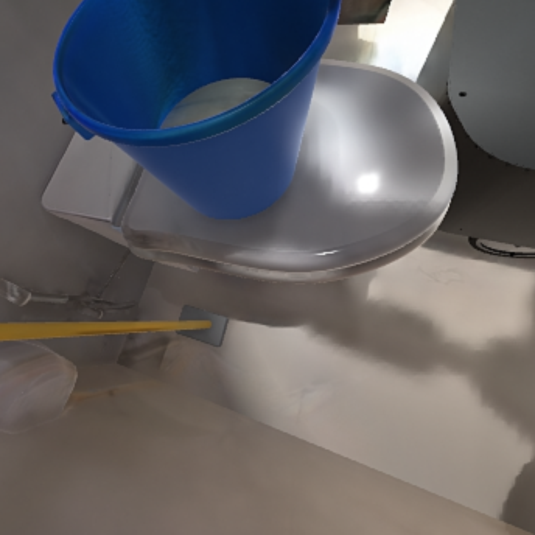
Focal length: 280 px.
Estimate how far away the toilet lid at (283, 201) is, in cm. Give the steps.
True size: about 44.4 cm
Edges: (196, 256), (438, 105)
Size in the image = sqrt((438 - 196)^2 + (256 - 105)^2) = 285 px
Depth = focal length * true size / size in the image = 280 * 44.4 / 285 = 43.6 cm
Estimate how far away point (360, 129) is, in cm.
44.4
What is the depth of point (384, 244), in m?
0.38
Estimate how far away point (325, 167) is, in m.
0.43
